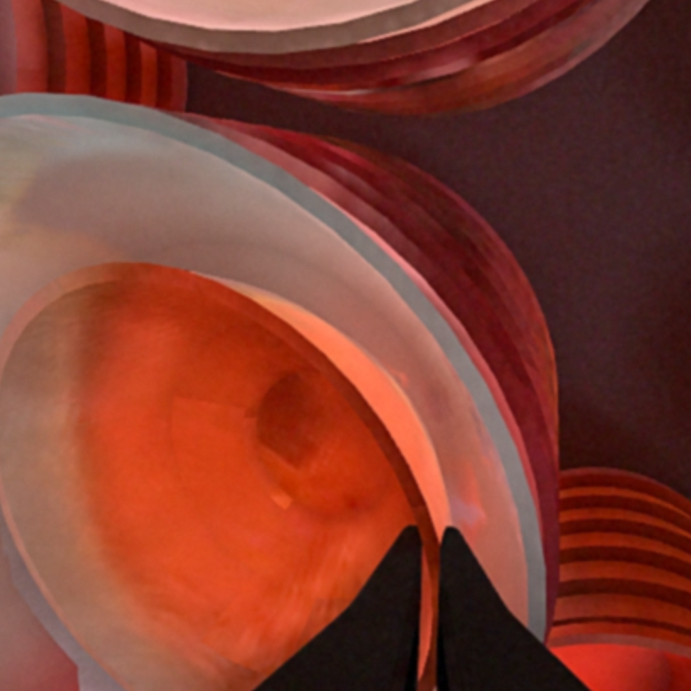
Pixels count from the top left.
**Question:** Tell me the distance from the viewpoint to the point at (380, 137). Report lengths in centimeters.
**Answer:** 25.7 cm

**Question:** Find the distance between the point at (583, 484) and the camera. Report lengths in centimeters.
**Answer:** 21.1 cm

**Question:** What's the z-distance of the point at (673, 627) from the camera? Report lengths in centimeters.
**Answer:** 13.4 cm

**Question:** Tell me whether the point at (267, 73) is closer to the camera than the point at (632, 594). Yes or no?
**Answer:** yes

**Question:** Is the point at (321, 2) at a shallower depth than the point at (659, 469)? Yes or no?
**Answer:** yes

